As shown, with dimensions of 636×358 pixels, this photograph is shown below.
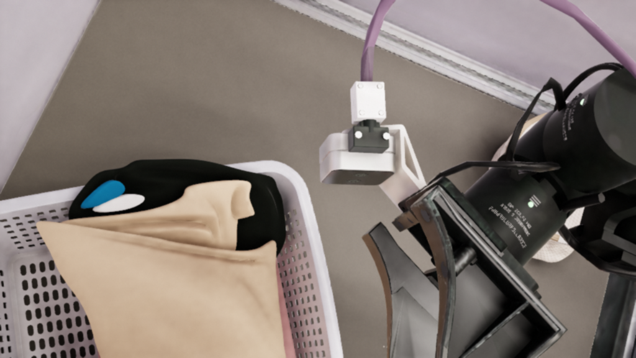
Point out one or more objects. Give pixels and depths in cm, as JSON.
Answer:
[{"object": "beige folded cloth", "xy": [198, 309], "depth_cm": 64.8}, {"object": "grey basket", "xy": [9, 255], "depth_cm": 73.1}]

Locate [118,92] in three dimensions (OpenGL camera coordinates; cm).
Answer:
(-23.0, 9.9, -80.8)

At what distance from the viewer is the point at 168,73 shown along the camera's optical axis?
82.6 centimetres

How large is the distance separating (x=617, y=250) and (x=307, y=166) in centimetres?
44.5

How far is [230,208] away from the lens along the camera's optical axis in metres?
0.69

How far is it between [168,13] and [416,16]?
1.055 feet

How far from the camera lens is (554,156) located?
1.329 ft

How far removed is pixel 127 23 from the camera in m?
0.83

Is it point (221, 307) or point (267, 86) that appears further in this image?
point (267, 86)

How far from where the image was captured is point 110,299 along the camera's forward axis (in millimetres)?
633

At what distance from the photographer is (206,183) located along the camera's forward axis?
678mm

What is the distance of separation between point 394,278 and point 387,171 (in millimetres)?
81

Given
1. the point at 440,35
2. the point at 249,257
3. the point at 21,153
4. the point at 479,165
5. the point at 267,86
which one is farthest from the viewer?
the point at 440,35

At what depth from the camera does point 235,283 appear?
67.5 cm

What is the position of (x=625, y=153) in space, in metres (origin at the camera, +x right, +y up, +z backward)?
(0.158, 0.013, -0.362)

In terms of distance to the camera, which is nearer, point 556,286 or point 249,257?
point 249,257

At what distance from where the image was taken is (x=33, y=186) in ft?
2.51

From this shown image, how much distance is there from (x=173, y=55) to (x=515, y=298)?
57.6cm
